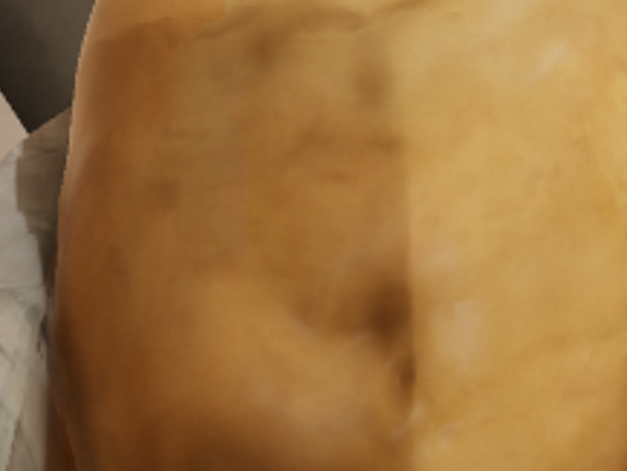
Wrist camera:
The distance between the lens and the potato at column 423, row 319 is 7.9 cm.
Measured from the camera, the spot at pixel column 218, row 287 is 8.0 cm away.
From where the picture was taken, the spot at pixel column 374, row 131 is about 8.1 cm away.
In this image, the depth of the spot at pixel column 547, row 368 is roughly 8.2 cm.
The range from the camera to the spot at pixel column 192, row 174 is 8.4 cm.
